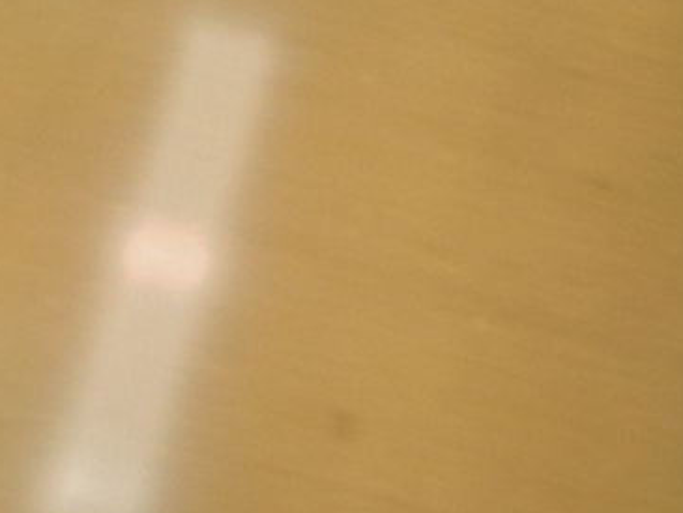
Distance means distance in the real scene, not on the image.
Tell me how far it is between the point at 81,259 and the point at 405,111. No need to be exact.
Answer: 9 cm
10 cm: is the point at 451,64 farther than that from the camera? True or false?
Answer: True
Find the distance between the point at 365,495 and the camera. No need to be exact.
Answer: 18 cm
